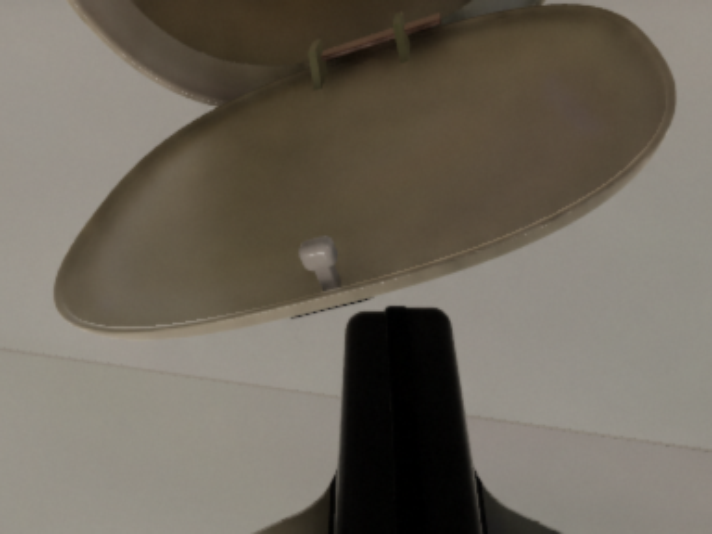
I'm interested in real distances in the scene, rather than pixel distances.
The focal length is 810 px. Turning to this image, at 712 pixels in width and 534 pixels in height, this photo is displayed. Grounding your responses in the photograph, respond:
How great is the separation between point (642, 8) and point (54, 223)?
0.985 ft

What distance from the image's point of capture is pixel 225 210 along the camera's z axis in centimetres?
15.1

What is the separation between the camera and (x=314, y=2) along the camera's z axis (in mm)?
256

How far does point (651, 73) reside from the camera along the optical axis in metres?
0.138

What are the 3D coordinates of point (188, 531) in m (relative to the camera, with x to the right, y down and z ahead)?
(-0.131, 0.207, 0.636)

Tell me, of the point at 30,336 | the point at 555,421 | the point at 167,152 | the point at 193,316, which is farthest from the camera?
the point at 555,421

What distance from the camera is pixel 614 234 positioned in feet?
1.378

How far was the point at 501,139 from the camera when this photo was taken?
0.135 meters

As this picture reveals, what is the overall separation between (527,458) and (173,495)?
0.260m

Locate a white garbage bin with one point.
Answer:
[423,91]

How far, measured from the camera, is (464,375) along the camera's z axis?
49.9 centimetres

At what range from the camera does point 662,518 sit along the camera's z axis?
2.008 feet

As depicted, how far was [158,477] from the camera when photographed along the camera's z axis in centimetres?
58.4

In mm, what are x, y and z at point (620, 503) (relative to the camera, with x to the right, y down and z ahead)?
(196, 176, 598)

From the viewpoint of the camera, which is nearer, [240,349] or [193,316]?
[193,316]

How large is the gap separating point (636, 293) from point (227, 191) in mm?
344

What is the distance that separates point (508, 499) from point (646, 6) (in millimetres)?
384

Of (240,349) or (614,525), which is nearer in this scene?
(240,349)
